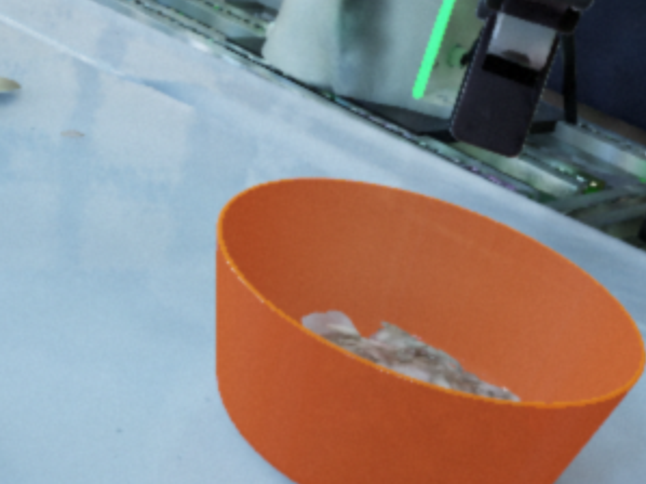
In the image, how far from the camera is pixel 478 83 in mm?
353

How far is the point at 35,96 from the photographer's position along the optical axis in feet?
1.763

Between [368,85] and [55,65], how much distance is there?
29.9cm

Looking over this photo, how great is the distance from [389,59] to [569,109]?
0.163m

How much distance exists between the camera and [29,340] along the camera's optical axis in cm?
34.1

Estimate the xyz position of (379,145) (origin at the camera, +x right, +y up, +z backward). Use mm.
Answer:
(28, 48, -611)

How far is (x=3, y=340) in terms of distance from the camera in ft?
1.109

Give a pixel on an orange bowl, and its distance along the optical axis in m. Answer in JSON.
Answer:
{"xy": [480, 444], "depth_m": 0.287}

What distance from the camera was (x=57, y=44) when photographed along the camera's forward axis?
643 mm

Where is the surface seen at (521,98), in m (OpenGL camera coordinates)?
(0.057, 0.042, -0.353)

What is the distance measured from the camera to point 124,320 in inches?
14.36

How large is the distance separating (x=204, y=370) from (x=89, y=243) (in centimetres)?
7.9

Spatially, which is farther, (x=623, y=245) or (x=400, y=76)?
(x=400, y=76)

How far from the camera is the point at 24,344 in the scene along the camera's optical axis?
33.9cm

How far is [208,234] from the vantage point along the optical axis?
439 millimetres

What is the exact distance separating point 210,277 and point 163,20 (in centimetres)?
56.3
